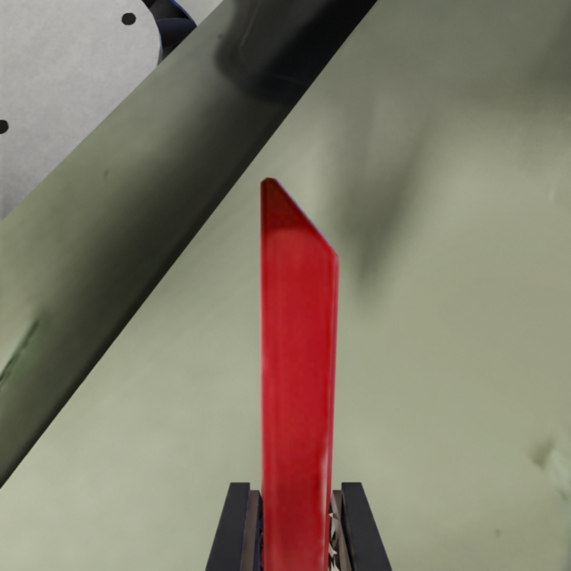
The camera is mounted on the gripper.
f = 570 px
Of the spot at pixel 327,455 and the spot at pixel 56,125, is the latter farther from the camera? True or false? true
Of the spot at pixel 328,280 and the spot at pixel 14,91, is the latter farther from the camera? True or false? true
Of the spot at pixel 301,288 and the spot at pixel 27,149, is the latter farther from the camera? True or false? true
Does the spot at pixel 38,85 lie beyond 70 centimetres of the camera? True or false? false
In three-dimensional space, how far apart are the spot at pixel 301,288 and the spot at pixel 38,85? Roughly is fine. 44 centimetres
Please compute the straight-line distance between the spot at pixel 56,125 and the spot at pixel 14,91. Roughly is fine. 5 centimetres
What's the length of the vector from the spot at pixel 27,149 to the spot at pixel 328,280? Roughly is fine. 42 centimetres
